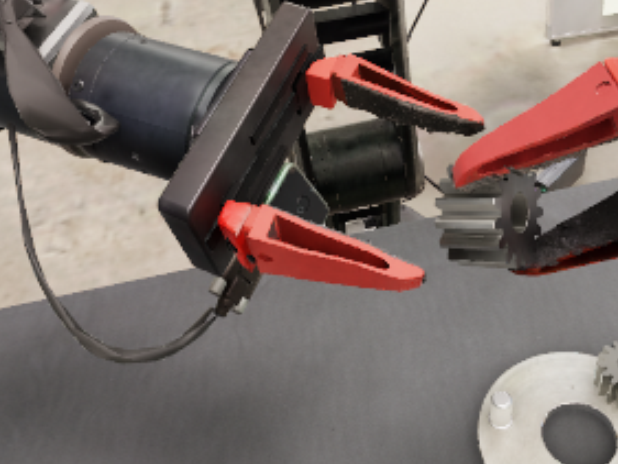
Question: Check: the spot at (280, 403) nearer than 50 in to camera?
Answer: Yes

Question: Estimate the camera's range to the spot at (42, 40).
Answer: Around 10.6 in

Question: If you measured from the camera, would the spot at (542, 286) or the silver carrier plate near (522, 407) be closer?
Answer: The silver carrier plate near (522, 407)

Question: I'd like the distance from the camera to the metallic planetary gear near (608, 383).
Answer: Around 18.1 in

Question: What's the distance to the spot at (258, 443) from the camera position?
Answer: Around 19.8 in

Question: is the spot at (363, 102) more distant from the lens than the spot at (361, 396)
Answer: No

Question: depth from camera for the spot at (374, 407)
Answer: Around 19.9 in

